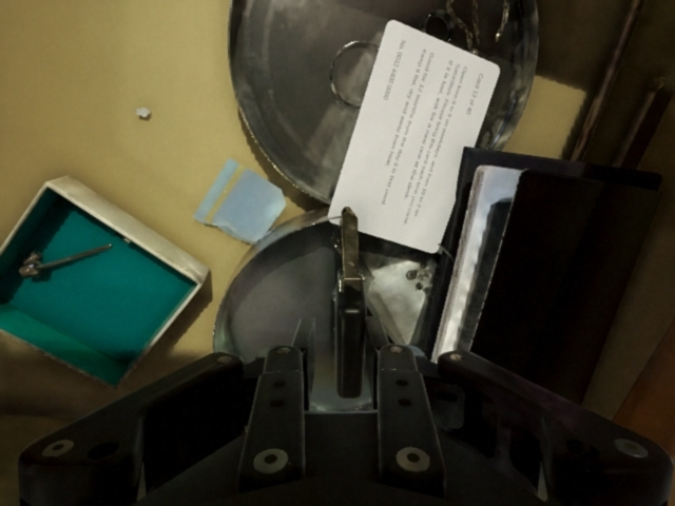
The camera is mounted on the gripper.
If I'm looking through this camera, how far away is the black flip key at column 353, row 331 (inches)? 6.5in.
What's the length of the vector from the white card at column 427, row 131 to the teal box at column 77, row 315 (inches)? 7.3in.
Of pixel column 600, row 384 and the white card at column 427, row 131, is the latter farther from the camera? No.
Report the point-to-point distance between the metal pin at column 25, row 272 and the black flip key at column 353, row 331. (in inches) 5.8in.
